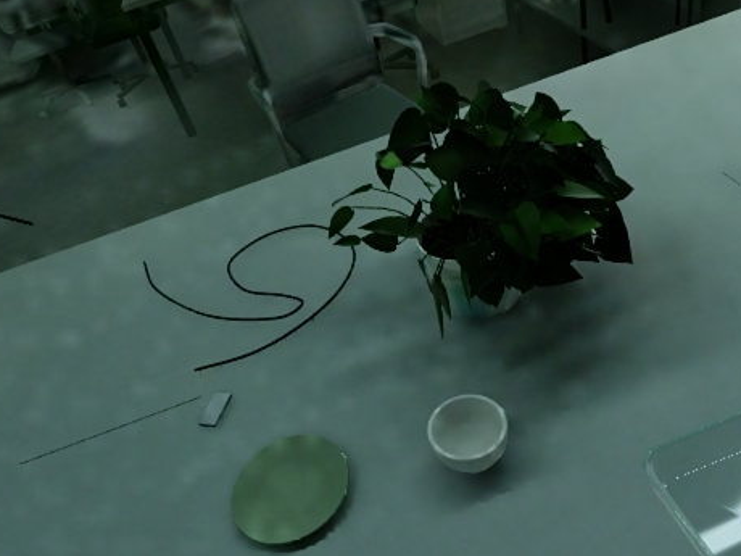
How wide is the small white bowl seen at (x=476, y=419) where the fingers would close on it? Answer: 9.6 centimetres
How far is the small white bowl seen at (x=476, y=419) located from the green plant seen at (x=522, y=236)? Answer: 24.5 centimetres
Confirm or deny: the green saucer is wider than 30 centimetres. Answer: nope
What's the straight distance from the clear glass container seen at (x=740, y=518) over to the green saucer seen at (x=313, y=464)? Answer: 50.6 centimetres
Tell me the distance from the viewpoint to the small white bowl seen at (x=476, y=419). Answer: 82.1 centimetres
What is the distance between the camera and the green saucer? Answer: 85.8 centimetres
